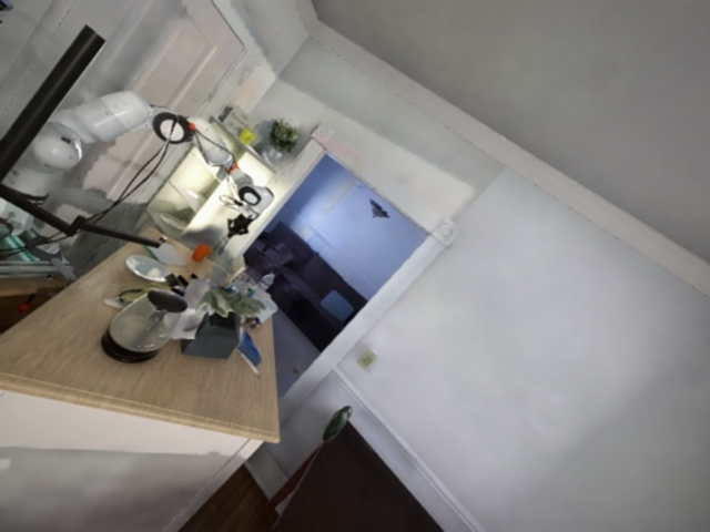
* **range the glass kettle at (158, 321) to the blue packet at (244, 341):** 0.43 metres
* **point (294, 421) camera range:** 1.59 metres
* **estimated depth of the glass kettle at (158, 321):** 0.72 metres
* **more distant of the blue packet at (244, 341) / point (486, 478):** point (486, 478)
